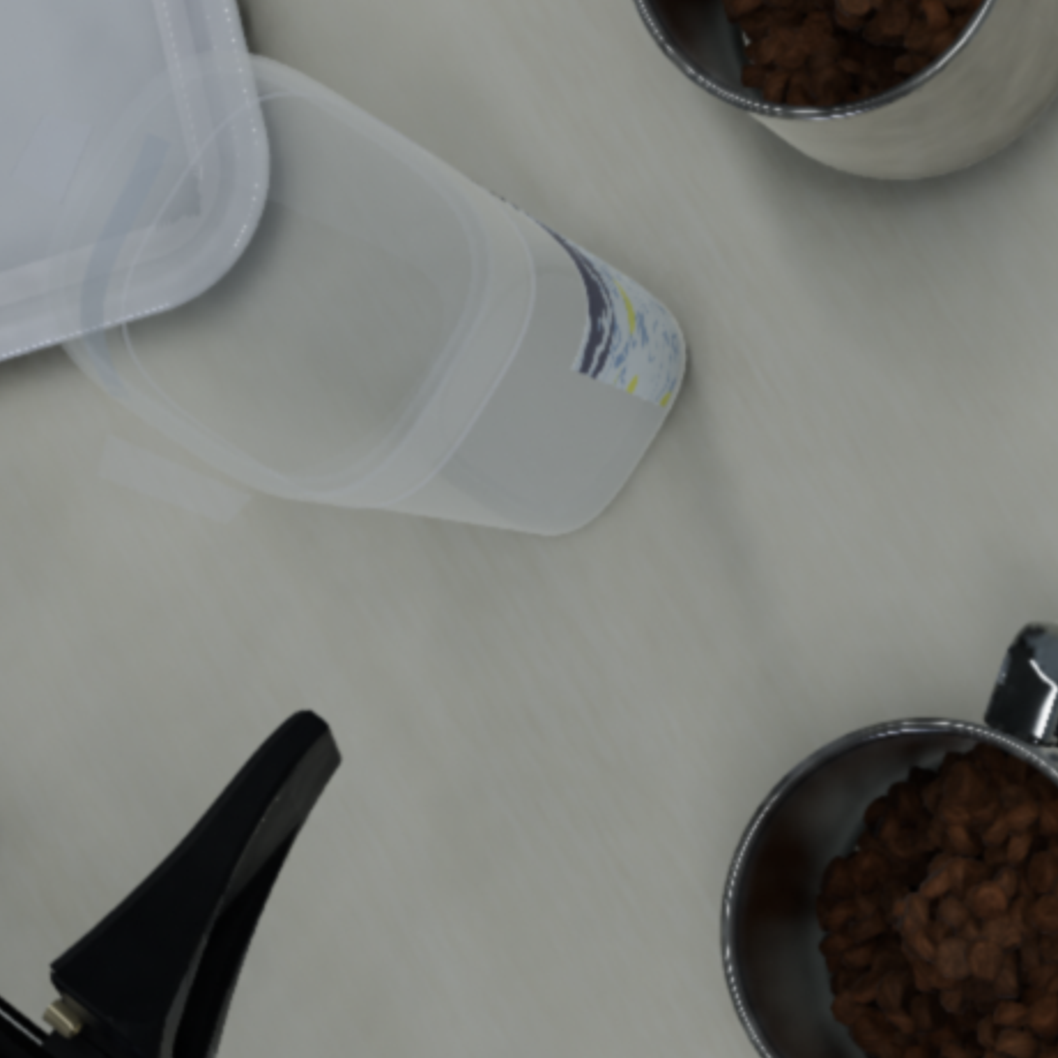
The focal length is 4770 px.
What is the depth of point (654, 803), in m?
1.012
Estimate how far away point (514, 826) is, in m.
1.020
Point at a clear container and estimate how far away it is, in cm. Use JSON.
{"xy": [424, 346], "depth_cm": 102.6}
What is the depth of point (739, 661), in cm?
101.0
